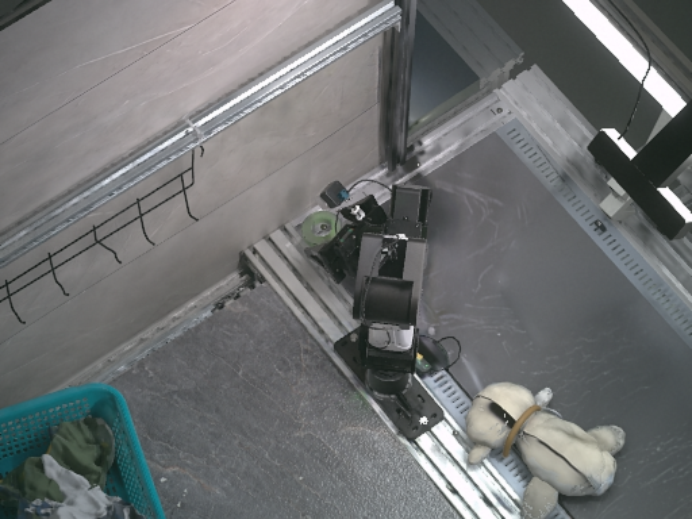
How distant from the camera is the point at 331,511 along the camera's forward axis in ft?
13.676

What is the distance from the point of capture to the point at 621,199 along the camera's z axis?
434.3cm

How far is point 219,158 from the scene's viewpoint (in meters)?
4.100

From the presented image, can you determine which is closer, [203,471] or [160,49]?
[160,49]

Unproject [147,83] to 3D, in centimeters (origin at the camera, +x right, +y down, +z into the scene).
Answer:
(-27.1, -24.1, 380.1)

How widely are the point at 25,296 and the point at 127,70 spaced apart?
0.462 metres

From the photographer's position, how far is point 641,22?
343.2 centimetres

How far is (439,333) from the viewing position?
4.308 m

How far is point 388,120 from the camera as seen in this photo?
4.346m

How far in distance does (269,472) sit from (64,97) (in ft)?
2.567

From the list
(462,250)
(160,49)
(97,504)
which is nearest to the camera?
(160,49)

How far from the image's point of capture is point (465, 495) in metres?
4.181

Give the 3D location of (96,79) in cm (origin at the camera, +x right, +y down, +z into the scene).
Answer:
(-33.2, -24.0, 370.7)

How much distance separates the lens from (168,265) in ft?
13.973

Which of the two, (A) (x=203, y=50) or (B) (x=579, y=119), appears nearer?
(A) (x=203, y=50)

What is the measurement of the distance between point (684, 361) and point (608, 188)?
1.071ft

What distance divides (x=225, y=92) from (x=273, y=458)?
0.598 meters
